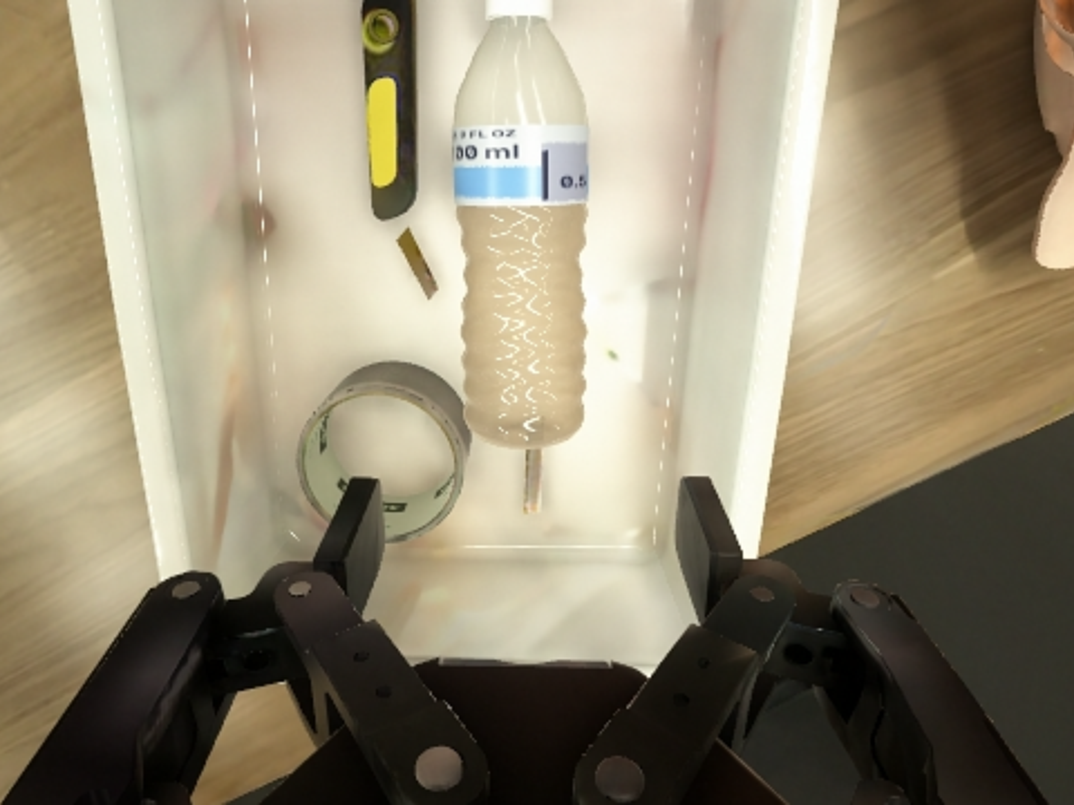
From the image, the width of the clear plastic water bottle at (517, 135) is estimated at 5.6 cm.
The longest side of the clear plastic water bottle at (517, 135) is approximately 18.5 cm.
From the look of it, the craft knife is 34.1 cm from the camera.
